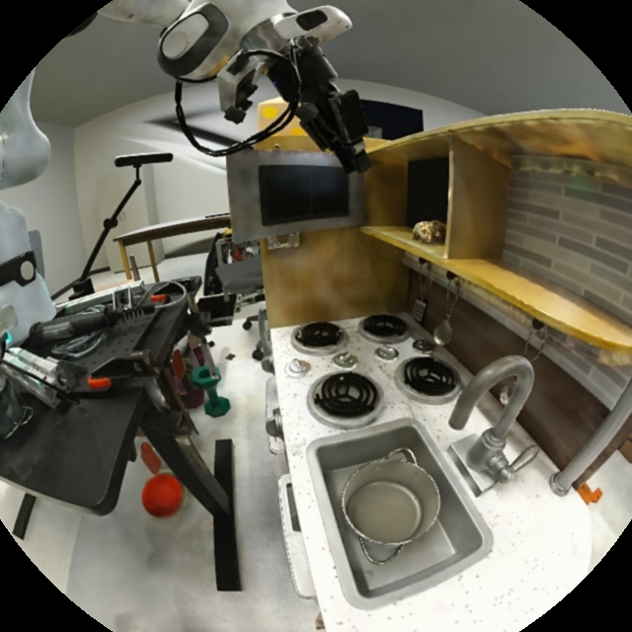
Question: Given the faucet near 489,374 and the chair near 243,280, return the one farther from the camera.
(1) the chair
(2) the faucet
Answer: (1)

Question: I want the one farther from the camera, pixel 242,484 or the silver pot near 386,499.
(1) the silver pot near 386,499
(2) pixel 242,484
Answer: (2)

Question: Any idea how far the silver pot near 386,499 is from the faucet near 489,374?
(1) 601 mm
(2) 167 mm
(3) 256 mm
(4) 392 mm
Answer: (3)

Question: In this picture, how far from the camera is the microwave door near 289,196?
(1) 1517 mm
(2) 2849 mm
(3) 430 mm
(4) 808 mm
Answer: (3)

Question: Say which is nearer to the lens: pixel 141,545 or pixel 317,477.
(1) pixel 141,545
(2) pixel 317,477
Answer: (2)

Question: How far back from the lens is pixel 168,415?
(1) 273 mm
(2) 481 mm
Answer: (1)

Question: What is the distance between the camera and pixel 279,257?
(1) 576 mm
(2) 1231 mm
Answer: (1)

Question: Compute the depth of pixel 220,333 in camera coordinates.
(1) 1757 mm
(2) 3048 mm
Answer: (1)

